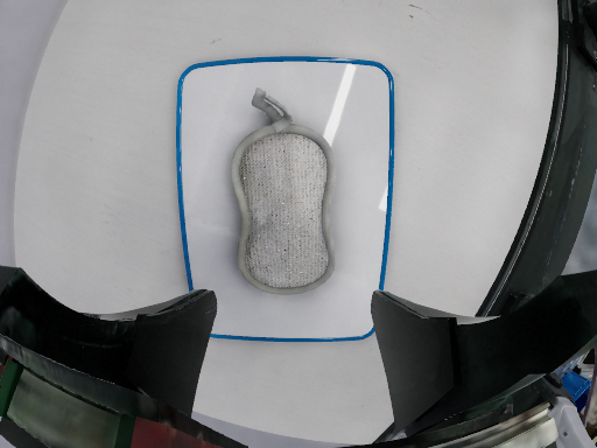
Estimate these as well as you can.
is the camera less than 10 centimeters away from the grey dish sponge located at (295, 223)
Yes or no?
No
Point (406, 147) and point (391, 433): which of them is farther from the lens?
Of point (406, 147) and point (391, 433), the more distant from the viewpoint is point (391, 433).
Tell which is farther away: point (543, 173) or point (384, 345).
When point (543, 173) and point (384, 345) are compared by camera distance, the farther is point (543, 173).
Depth of point (455, 341) from the viewer?
From the look of it, point (455, 341) is 6.0 centimeters from the camera.
